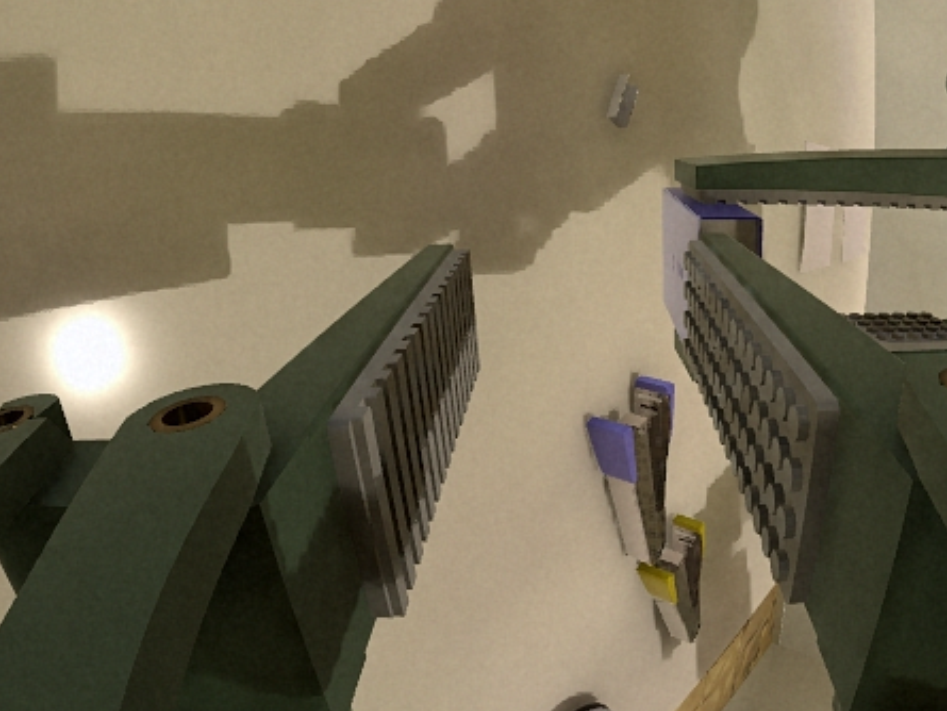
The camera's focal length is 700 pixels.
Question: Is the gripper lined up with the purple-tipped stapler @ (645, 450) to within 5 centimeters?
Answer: No

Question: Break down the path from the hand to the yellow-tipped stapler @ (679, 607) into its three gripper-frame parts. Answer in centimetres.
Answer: Right 6.1 centimeters, down 22.3 centimeters, forward 17.5 centimeters

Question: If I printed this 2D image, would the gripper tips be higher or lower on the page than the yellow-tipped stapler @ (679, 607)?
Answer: Higher

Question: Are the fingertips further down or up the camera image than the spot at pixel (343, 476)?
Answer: Up

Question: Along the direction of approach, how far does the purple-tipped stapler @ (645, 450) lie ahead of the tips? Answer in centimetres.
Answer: About 14.5 centimeters

